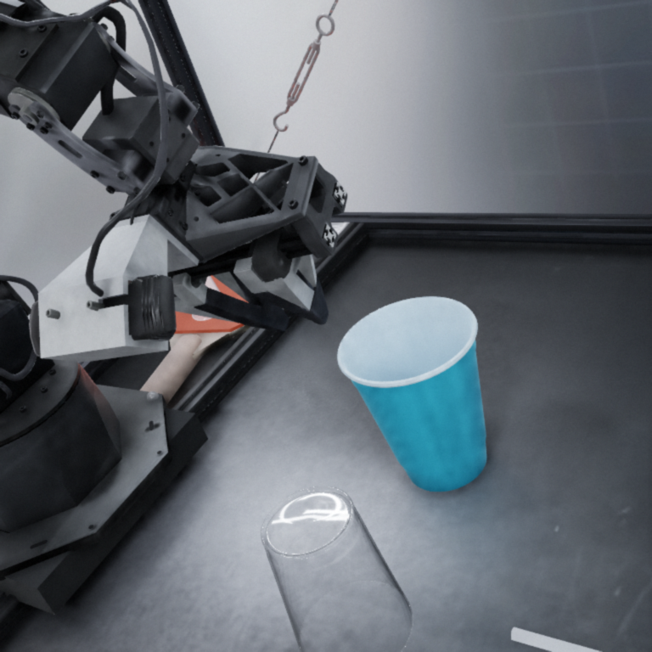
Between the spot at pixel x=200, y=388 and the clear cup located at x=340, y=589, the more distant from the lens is the spot at pixel x=200, y=388.
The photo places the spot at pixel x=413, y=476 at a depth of 683 millimetres.
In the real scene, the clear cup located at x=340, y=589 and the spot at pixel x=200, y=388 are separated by 345 millimetres, point to point.
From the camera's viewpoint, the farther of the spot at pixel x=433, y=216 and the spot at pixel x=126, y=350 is the spot at pixel x=433, y=216.
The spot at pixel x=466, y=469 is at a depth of 671 millimetres.
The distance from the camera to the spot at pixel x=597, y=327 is 782 millimetres.
